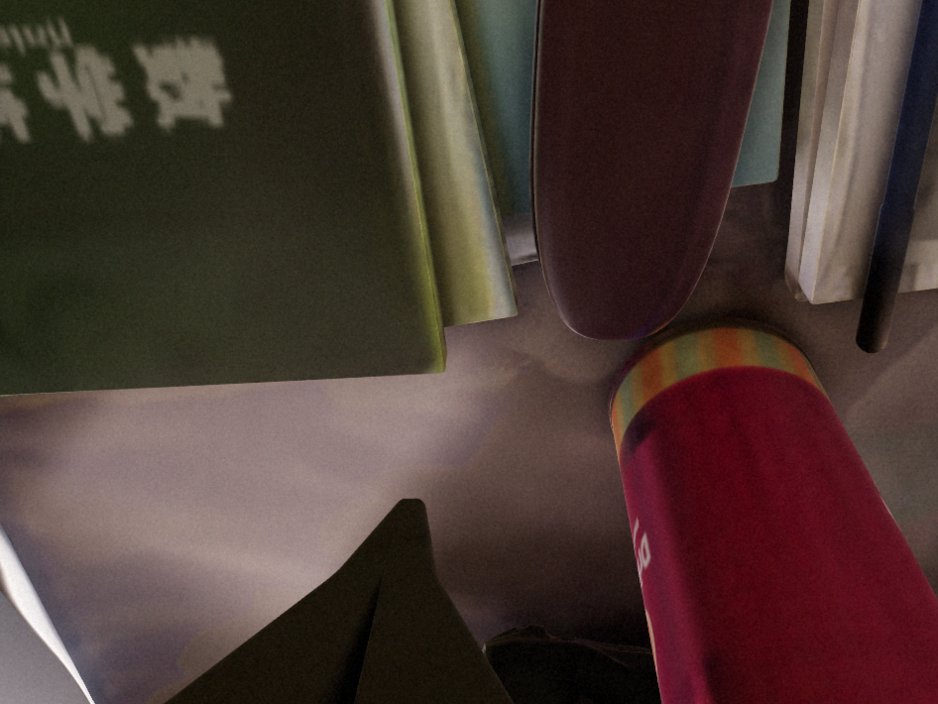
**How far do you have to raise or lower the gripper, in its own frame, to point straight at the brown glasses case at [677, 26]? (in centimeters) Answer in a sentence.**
In the gripper's frame, the brown glasses case at [677, 26] sits relative to its pointing line, up or down, at 8.6 cm up.

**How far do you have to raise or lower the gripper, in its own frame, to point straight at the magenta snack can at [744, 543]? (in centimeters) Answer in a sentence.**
In the gripper's frame, the magenta snack can at [744, 543] sits relative to its pointing line, up or down, at 4.3 cm down.

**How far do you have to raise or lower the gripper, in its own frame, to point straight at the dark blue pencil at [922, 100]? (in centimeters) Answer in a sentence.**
In the gripper's frame, the dark blue pencil at [922, 100] sits relative to its pointing line, up or down, at 6.7 cm up.

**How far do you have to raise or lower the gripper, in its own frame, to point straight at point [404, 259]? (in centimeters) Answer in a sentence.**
In the gripper's frame, point [404, 259] sits relative to its pointing line, up or down, at 1.8 cm up.

